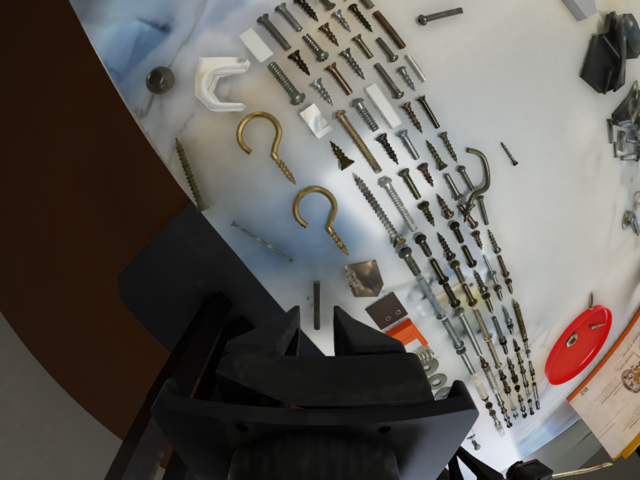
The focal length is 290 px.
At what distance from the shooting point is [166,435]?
0.071m

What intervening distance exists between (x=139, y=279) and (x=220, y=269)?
27.9 centimetres

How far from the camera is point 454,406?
6.7cm

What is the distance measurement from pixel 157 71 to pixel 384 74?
12.4cm

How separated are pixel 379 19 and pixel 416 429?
0.184 metres

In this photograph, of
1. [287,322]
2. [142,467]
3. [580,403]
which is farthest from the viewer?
[142,467]

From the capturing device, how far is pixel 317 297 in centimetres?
17.5

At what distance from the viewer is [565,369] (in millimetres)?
221

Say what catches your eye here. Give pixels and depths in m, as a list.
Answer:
- red lid (569, 358): 0.215 m
- long wood screw (364, 189): 0.153 m
- brass hook (289, 175): 0.151 m
- dark square plate (389, 308): 0.182 m
- dark grey rod (316, 292): 0.174 m

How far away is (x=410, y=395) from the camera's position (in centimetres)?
7.3

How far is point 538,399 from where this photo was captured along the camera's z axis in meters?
0.231

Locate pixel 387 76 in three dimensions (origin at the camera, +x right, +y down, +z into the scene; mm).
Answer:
(36, -87, 132)

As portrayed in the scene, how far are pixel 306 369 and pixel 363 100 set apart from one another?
0.127 metres

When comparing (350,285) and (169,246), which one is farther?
(169,246)

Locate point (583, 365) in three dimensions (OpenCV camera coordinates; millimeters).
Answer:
(320, 152, 217)

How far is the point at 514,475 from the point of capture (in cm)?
11.6

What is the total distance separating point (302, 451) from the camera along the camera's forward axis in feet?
0.199

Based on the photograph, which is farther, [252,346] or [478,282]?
[478,282]
